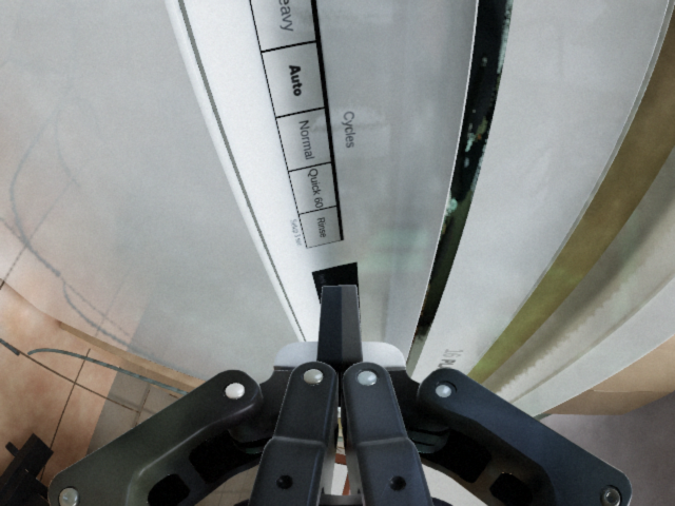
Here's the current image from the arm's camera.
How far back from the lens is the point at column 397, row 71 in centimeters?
8.4 cm.

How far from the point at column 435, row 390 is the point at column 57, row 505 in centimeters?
8.9 cm.

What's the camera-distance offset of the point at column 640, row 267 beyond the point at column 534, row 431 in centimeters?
2.7 cm.

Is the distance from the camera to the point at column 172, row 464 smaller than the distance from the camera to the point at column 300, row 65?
Yes.

